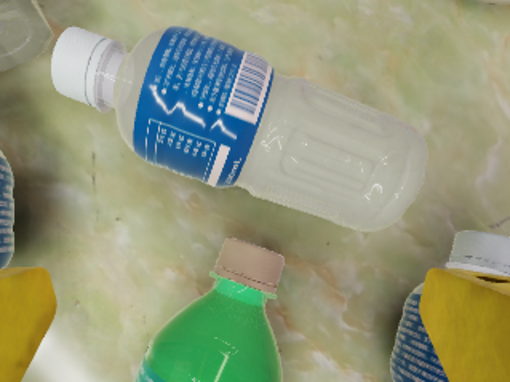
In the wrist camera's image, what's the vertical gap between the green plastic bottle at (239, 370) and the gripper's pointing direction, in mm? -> 51 millimetres down
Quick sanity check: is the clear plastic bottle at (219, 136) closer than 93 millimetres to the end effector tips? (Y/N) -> Y
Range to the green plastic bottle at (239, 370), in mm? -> approximately 117 millimetres
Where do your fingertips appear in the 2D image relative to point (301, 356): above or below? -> above
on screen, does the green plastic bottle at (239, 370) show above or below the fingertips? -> below
